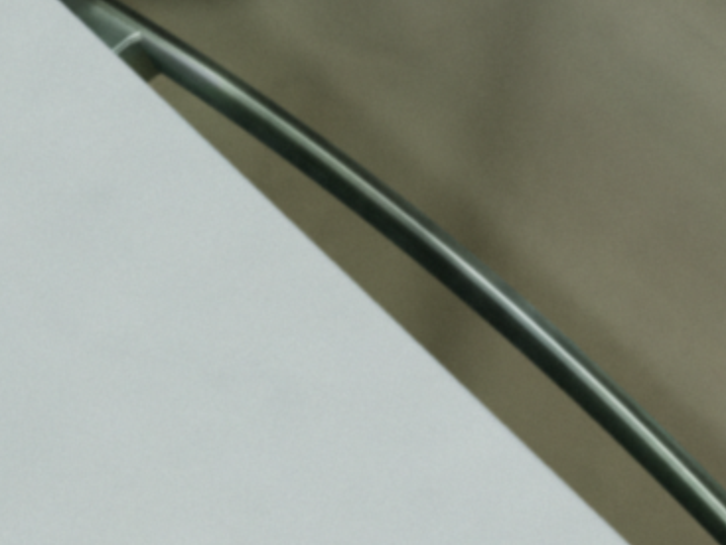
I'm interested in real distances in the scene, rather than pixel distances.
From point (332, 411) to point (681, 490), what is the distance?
16.0 cm

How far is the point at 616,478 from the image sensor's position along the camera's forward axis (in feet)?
6.706

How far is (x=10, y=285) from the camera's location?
1.076 m

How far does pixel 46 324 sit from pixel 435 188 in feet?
3.752

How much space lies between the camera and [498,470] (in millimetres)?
994

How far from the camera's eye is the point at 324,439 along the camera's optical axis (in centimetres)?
101.5

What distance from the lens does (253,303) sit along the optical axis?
3.441 feet

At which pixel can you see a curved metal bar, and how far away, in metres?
[223,91], 1.250 metres

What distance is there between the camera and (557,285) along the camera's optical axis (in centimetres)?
213.0

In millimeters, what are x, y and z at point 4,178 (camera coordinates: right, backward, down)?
(-124, -1100, -32)

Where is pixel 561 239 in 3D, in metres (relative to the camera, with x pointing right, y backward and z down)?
(0.134, -2.148, -0.022)

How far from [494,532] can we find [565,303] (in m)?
1.144

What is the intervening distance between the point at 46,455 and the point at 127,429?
28mm

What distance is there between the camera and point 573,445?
206.4 cm

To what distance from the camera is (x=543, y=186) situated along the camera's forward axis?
85.60 inches
